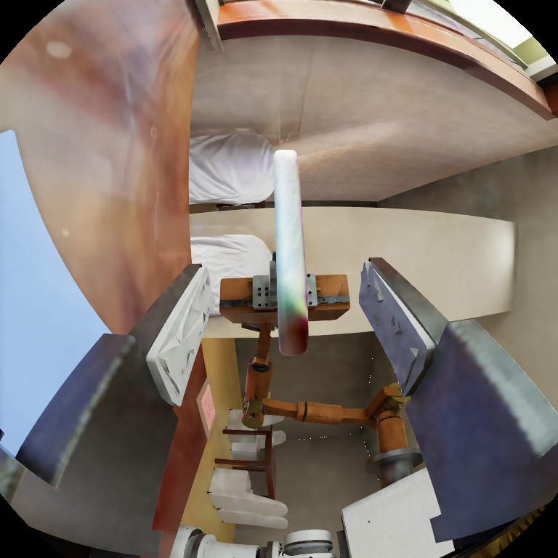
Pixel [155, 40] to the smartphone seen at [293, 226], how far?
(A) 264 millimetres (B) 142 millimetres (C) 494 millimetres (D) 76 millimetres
(C)
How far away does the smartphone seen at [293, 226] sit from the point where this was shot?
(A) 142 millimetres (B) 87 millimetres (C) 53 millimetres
(B)
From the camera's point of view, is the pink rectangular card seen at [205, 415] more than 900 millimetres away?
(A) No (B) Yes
(A)
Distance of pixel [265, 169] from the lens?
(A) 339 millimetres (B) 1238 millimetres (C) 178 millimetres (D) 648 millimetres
(B)
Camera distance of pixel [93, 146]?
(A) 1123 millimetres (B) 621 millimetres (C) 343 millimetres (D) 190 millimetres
(D)
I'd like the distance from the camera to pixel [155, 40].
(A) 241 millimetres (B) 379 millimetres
(A)
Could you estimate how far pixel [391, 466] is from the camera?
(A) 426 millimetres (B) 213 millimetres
(A)
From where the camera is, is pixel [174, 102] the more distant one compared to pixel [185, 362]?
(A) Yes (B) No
(A)
